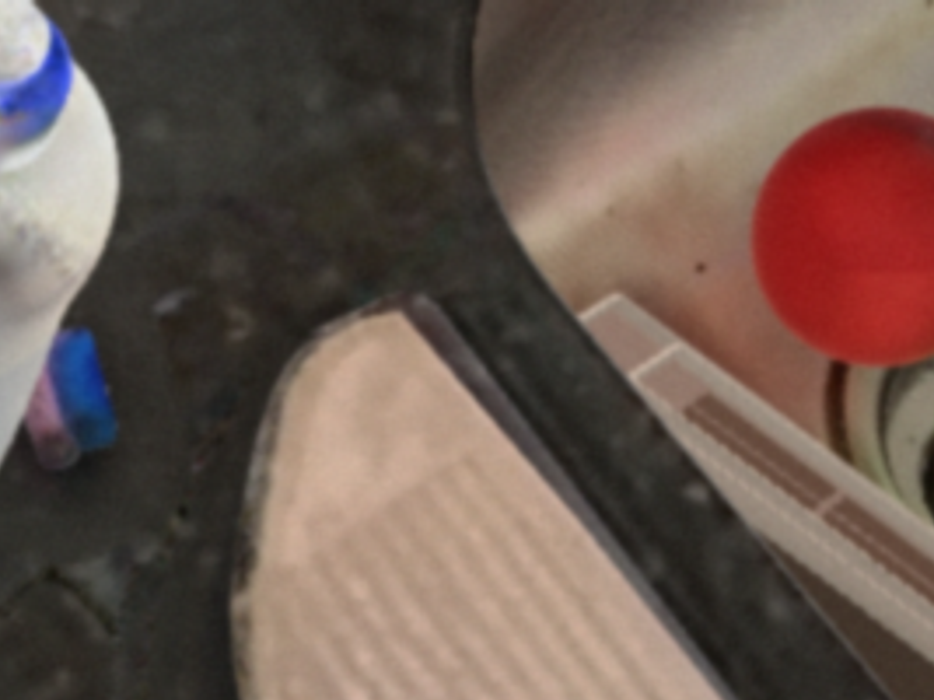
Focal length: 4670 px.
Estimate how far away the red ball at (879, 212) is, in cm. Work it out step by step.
True span ≈ 6.9 cm
Opposite edges: (879, 109), (879, 367)
Span in pixels = 367 − 109 = 258 px
Distance = focal length × true span / span in pixels = 4670 × 6.9 / 258 = 124.9 cm
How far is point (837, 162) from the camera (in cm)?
124.3
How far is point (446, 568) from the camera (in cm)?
102.3
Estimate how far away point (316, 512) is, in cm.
102.0
